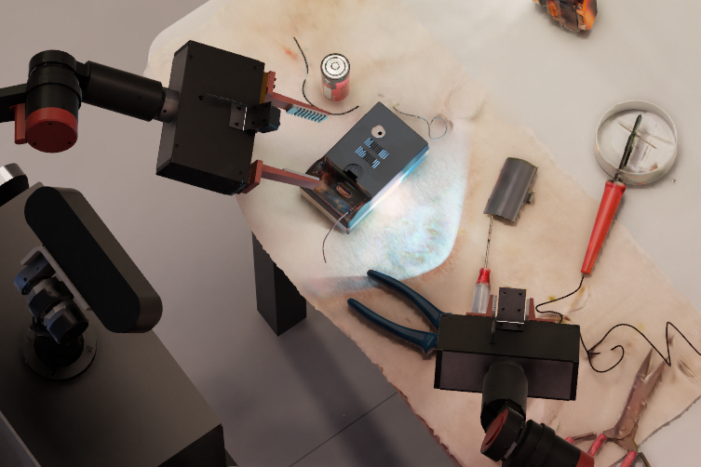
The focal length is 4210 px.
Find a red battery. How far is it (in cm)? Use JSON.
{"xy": [330, 76], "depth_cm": 449.2}
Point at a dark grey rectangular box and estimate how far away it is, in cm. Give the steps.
Position in the image: (370, 167)
Opposite edges: (320, 210), (406, 123)
Apparent size = √((406 − 320)² + (210 − 123)²) = 122 px
Actual size ≈ 13.1 cm
Distance from the camera = focal length × actual size / apparent size = 4210 × 13.1 / 122 = 452.1 cm
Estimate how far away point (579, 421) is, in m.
4.375
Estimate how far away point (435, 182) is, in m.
4.496
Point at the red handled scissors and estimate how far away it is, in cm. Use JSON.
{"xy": [635, 402], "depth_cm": 437.5}
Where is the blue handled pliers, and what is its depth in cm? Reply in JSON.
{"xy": [414, 338], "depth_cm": 440.3}
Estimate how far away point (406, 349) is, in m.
4.418
